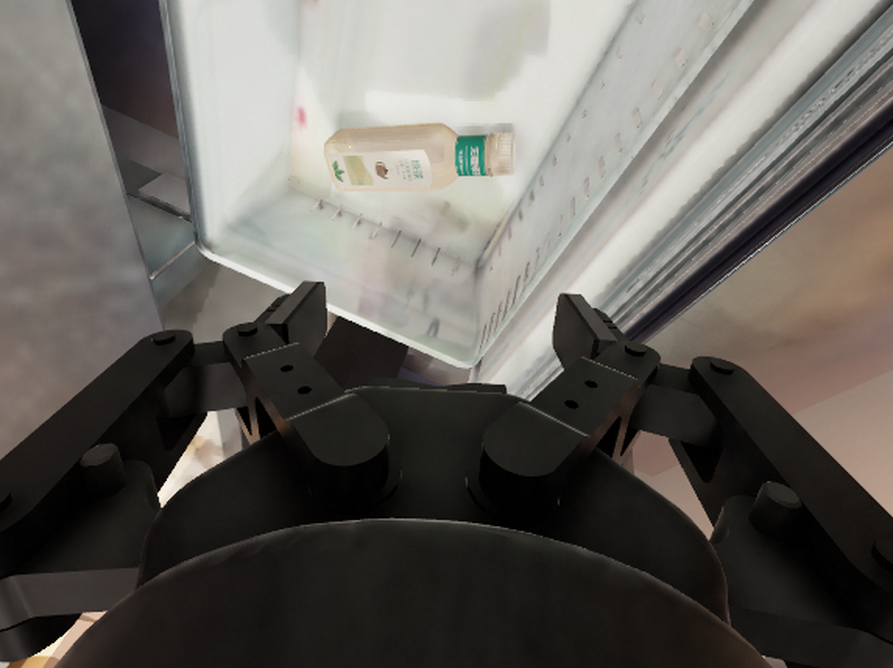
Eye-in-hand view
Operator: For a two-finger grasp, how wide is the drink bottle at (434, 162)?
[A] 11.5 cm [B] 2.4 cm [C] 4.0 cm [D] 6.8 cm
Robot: [D]
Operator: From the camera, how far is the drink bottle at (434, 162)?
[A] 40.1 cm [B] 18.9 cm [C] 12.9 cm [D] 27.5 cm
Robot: [A]
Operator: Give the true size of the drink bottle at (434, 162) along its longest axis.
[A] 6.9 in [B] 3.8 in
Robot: [A]
